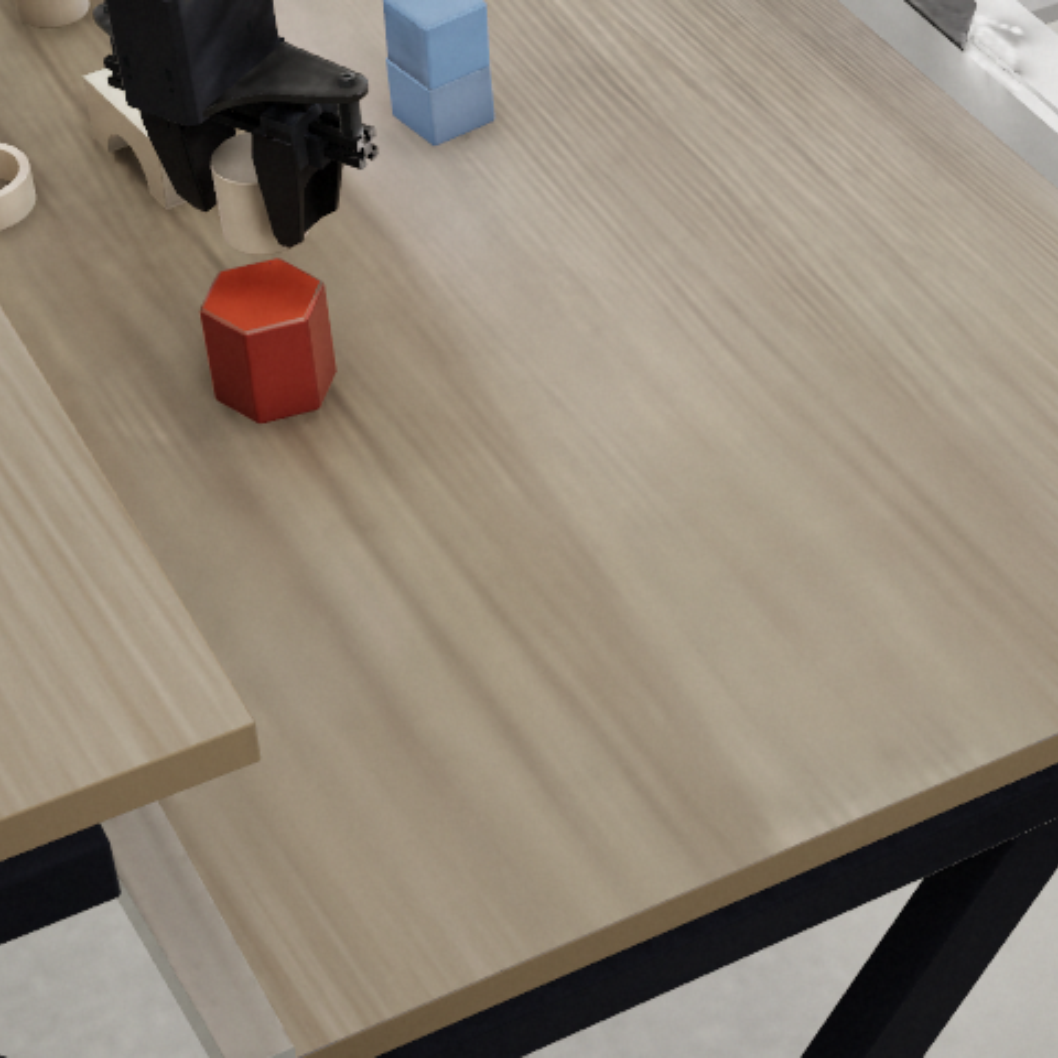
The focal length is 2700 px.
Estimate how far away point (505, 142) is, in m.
1.03
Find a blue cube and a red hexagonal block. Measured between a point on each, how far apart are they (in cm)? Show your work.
Blue cube: at (424, 106), depth: about 102.5 cm
Red hexagonal block: at (245, 340), depth: about 88.8 cm
Gap across the image: about 11.0 cm
Depth gap = 102.5 - 88.8 = 13.7 cm
Total distance = sqrt(gap across the image^2 + depth gap^2) = sqrt(11.0^2 + 13.7^2) = 17.6 cm
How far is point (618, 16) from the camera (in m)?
1.10
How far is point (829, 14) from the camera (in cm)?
109.6
